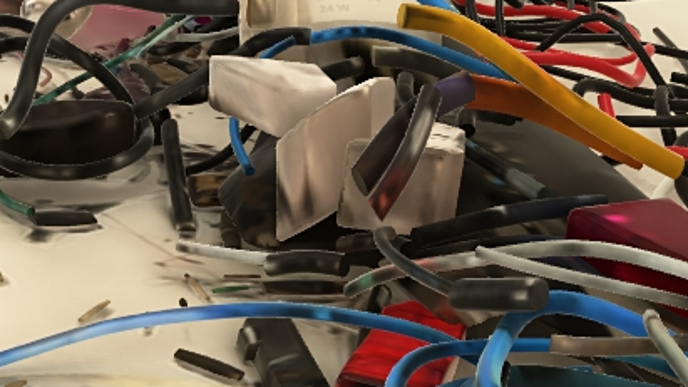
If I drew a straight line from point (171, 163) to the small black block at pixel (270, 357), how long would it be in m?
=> 0.111
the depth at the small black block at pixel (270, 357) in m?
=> 0.302
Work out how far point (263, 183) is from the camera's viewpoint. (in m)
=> 0.377
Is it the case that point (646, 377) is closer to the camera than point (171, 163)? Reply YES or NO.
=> YES
